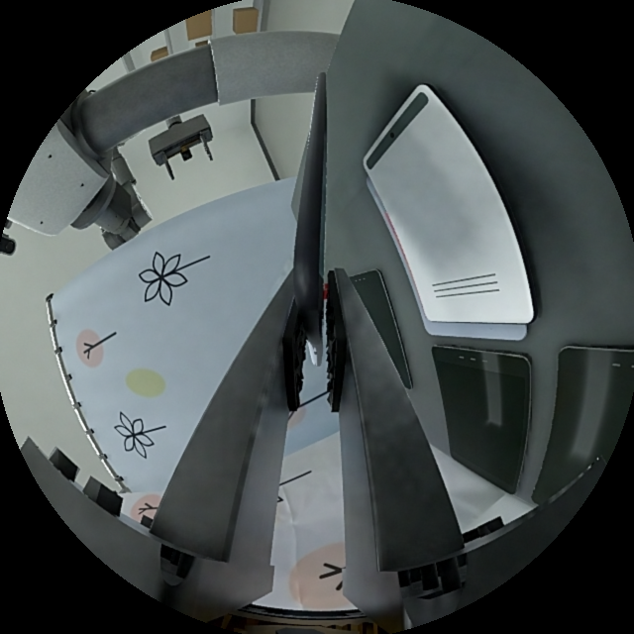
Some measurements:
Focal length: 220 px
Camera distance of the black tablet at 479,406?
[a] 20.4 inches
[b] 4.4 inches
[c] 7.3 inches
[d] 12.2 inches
c
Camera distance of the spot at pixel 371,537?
0.5 inches.
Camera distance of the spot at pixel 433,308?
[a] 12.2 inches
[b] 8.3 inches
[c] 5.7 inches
b
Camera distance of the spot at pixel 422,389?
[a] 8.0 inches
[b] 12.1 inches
b
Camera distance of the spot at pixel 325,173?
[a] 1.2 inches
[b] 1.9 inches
b
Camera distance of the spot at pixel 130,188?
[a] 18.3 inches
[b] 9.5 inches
a
